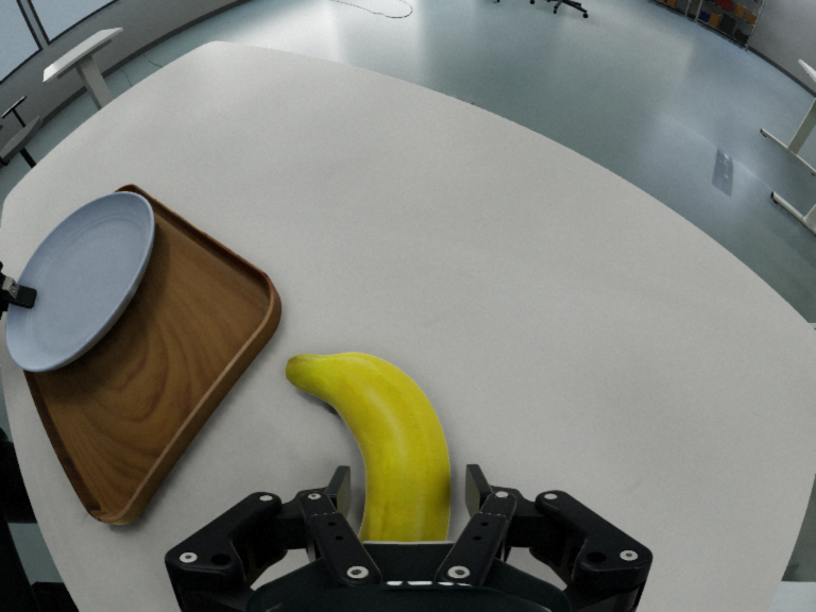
Q: From the tips of the fingers, how far forward along the approach axis is the spot at pixel (340, 106)? Report lengths in m. Round it.
A: 0.19
Q: From the tips of the fingers, how far forward along the approach axis is the light blue plate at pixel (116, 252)? Report lengths in m. Round it.
A: 0.09
Q: From the tips of the fingers, how far forward along the approach axis is the spot at pixel (15, 344)? Report lengths in m. Round it.
A: 0.02
